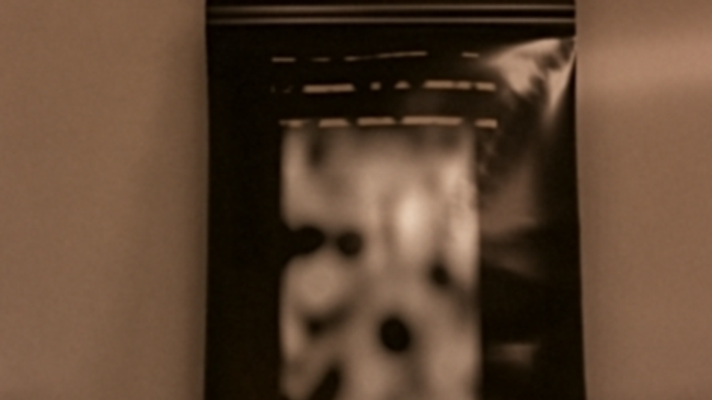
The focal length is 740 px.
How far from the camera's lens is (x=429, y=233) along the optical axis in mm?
116

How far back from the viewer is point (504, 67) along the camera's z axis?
12.6 cm

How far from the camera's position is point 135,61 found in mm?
140

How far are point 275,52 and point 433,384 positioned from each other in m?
0.06

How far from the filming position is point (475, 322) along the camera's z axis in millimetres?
116

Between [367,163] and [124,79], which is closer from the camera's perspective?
[367,163]

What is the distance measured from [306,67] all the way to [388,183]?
2.6 cm

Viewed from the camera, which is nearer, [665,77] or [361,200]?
[361,200]

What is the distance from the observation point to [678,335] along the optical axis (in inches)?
5.25

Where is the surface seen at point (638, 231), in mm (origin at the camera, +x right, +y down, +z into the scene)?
(52, 6, 135)

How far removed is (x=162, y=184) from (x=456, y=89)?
57 mm

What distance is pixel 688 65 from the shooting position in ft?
0.46

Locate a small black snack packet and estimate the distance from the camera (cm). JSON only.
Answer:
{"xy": [438, 97], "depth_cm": 12.2}

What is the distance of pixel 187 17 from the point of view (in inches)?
5.54

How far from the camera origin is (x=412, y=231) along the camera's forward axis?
0.381 feet

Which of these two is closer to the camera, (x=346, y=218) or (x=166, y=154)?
(x=346, y=218)

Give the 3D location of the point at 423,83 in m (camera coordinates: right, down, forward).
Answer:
(0.011, -0.020, 0.123)

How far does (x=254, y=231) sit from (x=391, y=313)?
0.084 feet
